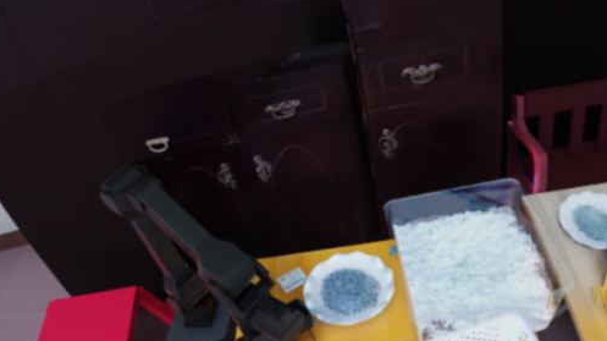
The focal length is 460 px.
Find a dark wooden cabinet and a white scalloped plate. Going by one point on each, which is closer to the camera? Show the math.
Dark wooden cabinet: pixel (290, 77), depth ~ 113.1 cm
White scalloped plate: pixel (312, 289), depth ~ 95.1 cm
Compare the depths: 95.1 < 113.1
Closer to the camera: white scalloped plate
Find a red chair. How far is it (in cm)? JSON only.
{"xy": [539, 172], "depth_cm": 109.4}
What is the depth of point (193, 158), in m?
1.298
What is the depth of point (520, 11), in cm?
127.8
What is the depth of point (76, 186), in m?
1.373
